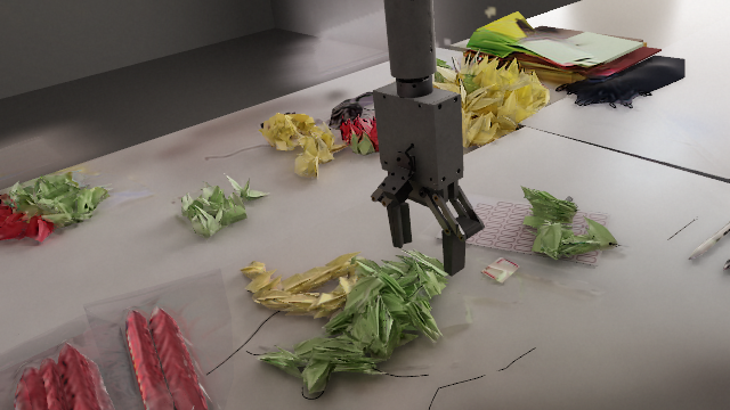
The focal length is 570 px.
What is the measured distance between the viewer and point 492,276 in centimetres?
66.8

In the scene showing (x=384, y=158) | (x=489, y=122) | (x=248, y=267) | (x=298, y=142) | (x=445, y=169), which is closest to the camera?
(x=445, y=169)

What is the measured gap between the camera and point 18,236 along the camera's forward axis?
0.92 metres

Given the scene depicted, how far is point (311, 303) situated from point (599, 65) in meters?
0.88

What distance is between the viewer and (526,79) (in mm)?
1116

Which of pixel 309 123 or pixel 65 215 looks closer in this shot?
pixel 65 215

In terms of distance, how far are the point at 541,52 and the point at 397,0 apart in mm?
849

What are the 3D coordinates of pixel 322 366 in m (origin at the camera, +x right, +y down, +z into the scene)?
(-0.042, 0.157, 0.555)

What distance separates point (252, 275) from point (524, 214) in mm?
370

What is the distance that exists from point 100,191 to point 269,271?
1.452 feet

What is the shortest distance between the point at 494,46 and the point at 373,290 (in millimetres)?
939

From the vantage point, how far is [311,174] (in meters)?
1.00

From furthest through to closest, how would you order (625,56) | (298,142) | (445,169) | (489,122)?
(625,56) > (298,142) > (489,122) > (445,169)

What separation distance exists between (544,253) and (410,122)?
0.25 meters

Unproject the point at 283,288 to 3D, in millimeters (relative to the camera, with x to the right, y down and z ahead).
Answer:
(-97, 99, 678)

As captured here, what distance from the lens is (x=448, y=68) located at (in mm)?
1204

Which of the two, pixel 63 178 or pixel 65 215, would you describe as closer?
pixel 65 215

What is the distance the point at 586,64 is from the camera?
1195mm

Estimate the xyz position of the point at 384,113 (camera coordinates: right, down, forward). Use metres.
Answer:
(0.021, -0.098, 0.608)

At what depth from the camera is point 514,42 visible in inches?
53.09

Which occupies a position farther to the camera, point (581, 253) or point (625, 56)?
point (625, 56)

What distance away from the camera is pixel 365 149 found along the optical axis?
3.426 feet

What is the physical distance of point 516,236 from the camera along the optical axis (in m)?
0.73
